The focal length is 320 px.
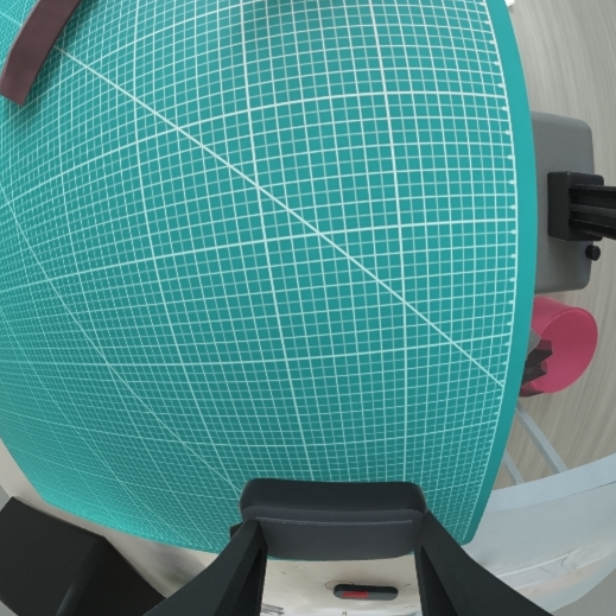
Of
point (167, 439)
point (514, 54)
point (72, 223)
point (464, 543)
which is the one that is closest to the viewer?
point (514, 54)

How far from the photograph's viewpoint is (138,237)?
12.2 cm

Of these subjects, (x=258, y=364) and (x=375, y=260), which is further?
(x=258, y=364)

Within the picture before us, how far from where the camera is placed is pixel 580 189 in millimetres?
439

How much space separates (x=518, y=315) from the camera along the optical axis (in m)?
0.118

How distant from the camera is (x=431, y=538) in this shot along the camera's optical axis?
75 mm

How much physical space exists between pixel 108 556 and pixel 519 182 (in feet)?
1.502

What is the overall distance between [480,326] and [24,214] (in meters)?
0.238

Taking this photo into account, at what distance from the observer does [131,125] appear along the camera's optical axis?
10.5 centimetres

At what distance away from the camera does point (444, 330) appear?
12.4cm

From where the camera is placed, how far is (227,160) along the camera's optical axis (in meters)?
0.109

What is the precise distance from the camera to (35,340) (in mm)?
150

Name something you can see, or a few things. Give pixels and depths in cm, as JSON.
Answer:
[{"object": "dark grey rounded slab", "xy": [386, 595], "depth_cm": 21.0}, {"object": "dark case", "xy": [75, 546], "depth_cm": 21.3}]

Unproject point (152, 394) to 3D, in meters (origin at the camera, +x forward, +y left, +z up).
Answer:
(0.150, 0.081, -0.045)

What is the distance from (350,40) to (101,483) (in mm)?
317

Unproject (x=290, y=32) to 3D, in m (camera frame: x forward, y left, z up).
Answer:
(0.089, 0.009, 0.103)

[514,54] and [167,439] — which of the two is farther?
[167,439]

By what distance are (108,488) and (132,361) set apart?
0.146 metres
